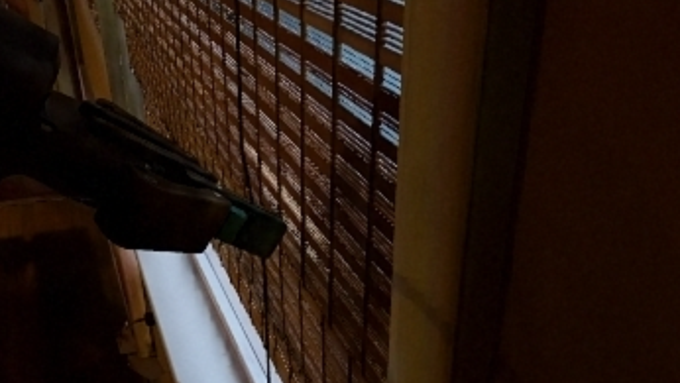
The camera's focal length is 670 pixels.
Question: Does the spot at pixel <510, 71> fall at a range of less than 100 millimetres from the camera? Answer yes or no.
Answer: no

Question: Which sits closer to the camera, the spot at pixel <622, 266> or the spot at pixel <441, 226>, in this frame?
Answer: the spot at pixel <622, 266>

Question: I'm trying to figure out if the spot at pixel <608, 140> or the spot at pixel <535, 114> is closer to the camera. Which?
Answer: the spot at pixel <608, 140>

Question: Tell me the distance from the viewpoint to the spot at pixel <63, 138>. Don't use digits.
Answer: two hundred sixty-seven millimetres

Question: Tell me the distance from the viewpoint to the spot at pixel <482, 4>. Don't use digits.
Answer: one hundred sixty-nine millimetres

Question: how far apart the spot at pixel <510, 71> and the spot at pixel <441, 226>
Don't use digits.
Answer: fifty-two millimetres

